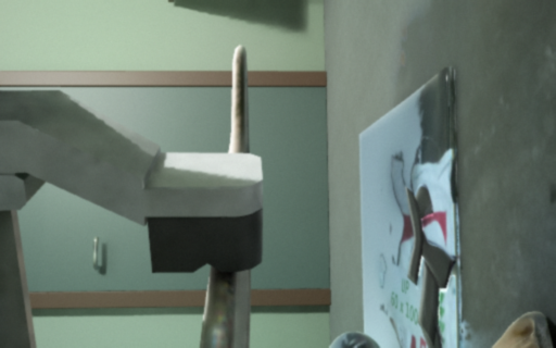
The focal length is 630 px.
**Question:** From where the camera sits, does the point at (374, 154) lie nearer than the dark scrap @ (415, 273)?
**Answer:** No.

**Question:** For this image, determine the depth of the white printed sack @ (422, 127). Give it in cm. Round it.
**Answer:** That's 117 cm.

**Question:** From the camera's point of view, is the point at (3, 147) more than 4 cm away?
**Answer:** Yes.

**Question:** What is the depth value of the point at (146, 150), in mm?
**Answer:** 105 mm or so.

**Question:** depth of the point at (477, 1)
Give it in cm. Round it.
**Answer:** 93 cm.

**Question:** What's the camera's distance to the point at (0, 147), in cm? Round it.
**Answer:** 9 cm.

